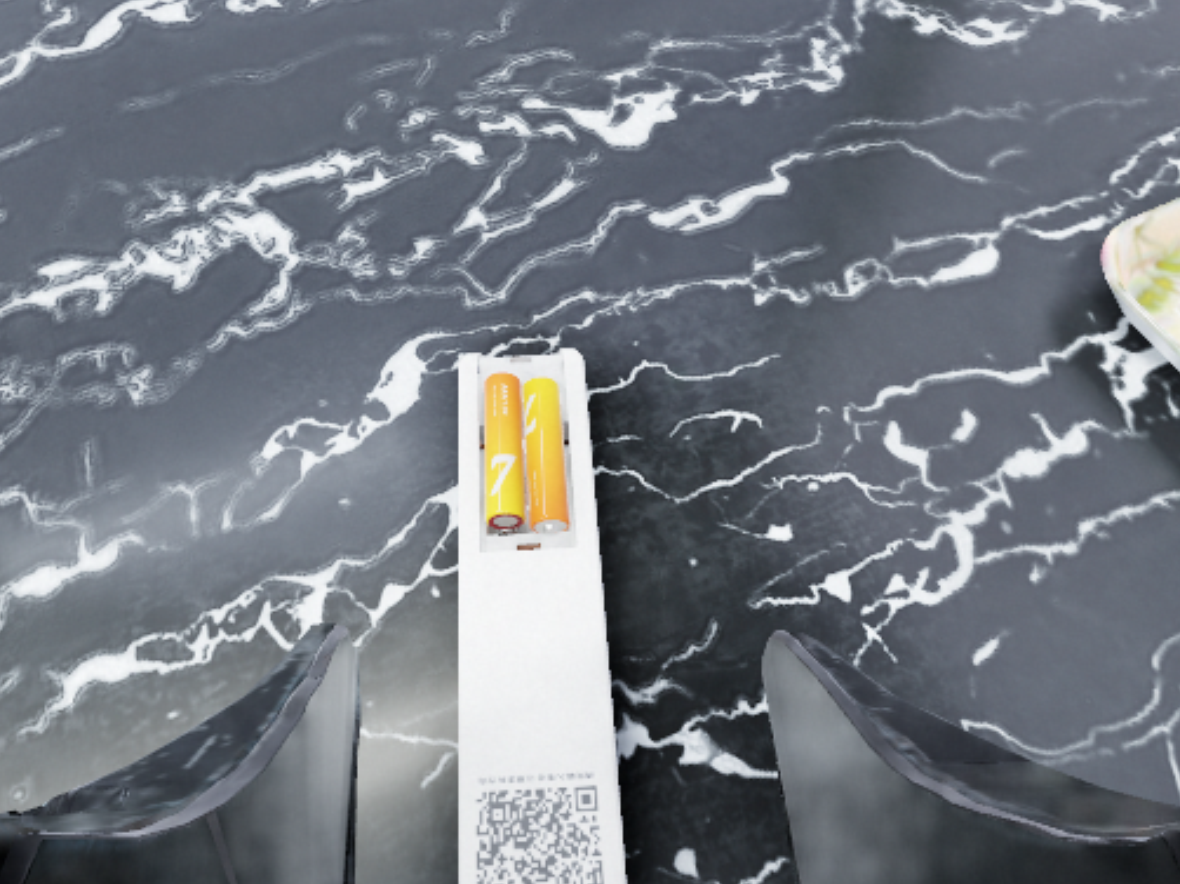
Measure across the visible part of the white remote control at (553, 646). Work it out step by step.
Physical size ~ 3.5 cm
Edges: (458, 646), (606, 646)
Apparent size = 606 - 458 = 148 px
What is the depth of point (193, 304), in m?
0.27
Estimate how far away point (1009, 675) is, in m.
0.21
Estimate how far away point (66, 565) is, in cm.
22.7
